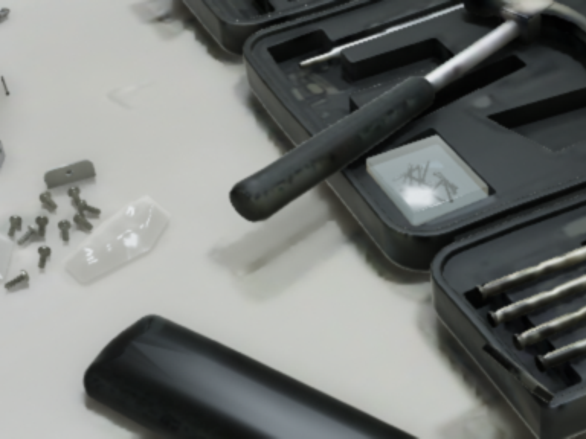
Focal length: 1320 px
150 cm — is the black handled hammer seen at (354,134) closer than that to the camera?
yes

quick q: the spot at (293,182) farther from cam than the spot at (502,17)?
no

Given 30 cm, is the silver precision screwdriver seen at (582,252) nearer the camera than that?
no

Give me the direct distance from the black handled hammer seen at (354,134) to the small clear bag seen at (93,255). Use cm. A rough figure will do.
14 cm

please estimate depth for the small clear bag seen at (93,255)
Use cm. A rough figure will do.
66 cm

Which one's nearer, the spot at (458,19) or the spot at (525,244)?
the spot at (525,244)

